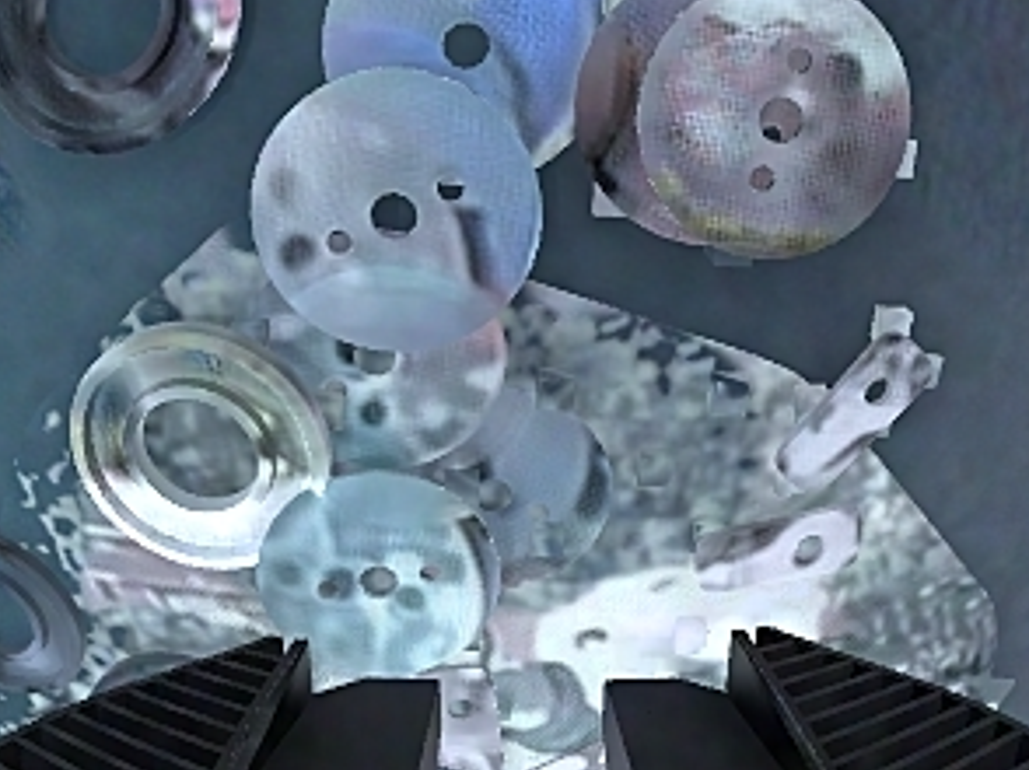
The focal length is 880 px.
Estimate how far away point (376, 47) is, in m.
0.130
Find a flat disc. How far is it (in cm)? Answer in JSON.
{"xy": [691, 131], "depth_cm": 12.7}
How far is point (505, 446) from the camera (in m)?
0.155
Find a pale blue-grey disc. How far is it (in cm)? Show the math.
Location: (442, 523)
Opposite edges: (256, 572), (500, 572)
Apparent size = 500 − 256 = 244 px
Actual size ≈ 4.4 cm
Distance = focal length × actual size ÷ apparent size = 880 × 4.4 ÷ 244 = 15.9 cm
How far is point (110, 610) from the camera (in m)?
0.168
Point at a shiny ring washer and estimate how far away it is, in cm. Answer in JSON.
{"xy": [225, 365], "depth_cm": 14.0}
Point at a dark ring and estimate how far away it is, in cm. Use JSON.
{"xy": [36, 89], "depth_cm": 12.7}
